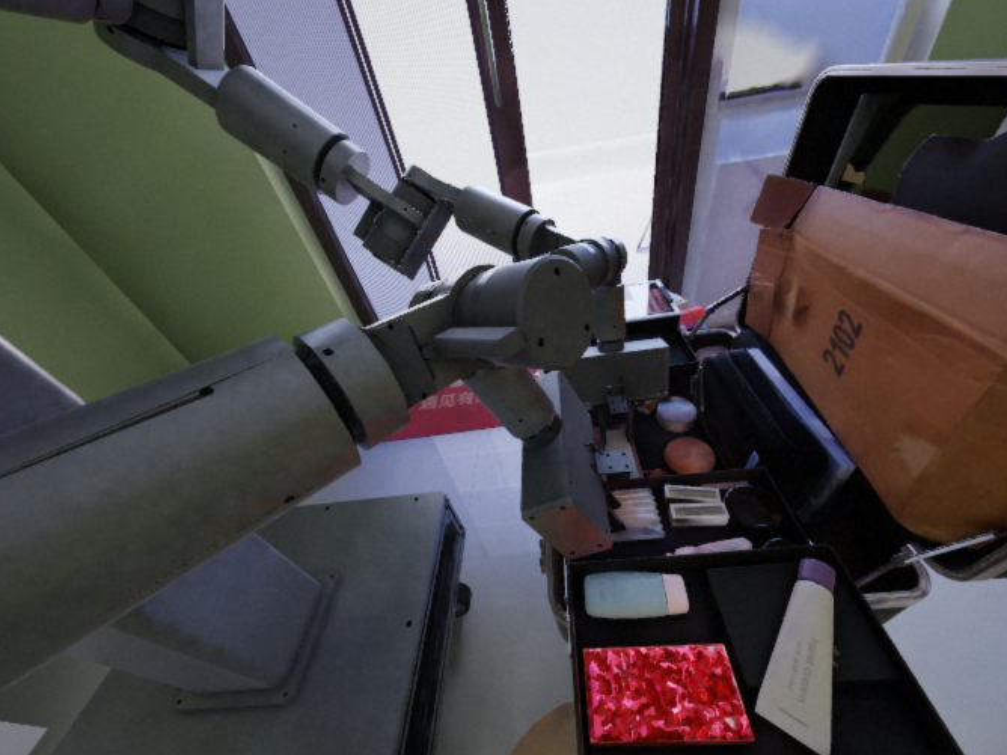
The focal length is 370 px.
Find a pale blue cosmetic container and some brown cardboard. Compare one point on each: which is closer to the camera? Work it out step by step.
Pale blue cosmetic container: pixel (638, 602), depth ≈ 34.7 cm
Brown cardboard: pixel (968, 332), depth ≈ 29.9 cm
Depths: 29.9 < 34.7
Closer: brown cardboard
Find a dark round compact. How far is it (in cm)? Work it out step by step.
Location: (749, 510)
Edges: (752, 485), (752, 536)
Size in pixels = 536 − 485 = 51 px
Physical size ≈ 6.2 cm
Depth = focal length × physical size ÷ size in pixels = 370 × 6.2 ÷ 51 = 45.0 cm
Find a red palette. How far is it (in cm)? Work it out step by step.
Location: (686, 677)
Edges: (586, 699), (739, 693)
Size in pixels = √((739 − 586)² + (699 − 693)²) = 153 px
Physical size ≈ 12.1 cm
Depth = focal length × physical size ÷ size in pixels = 370 × 12.1 ÷ 153 = 29.3 cm
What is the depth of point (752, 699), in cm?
30.2
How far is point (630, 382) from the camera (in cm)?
56.4
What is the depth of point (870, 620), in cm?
31.3
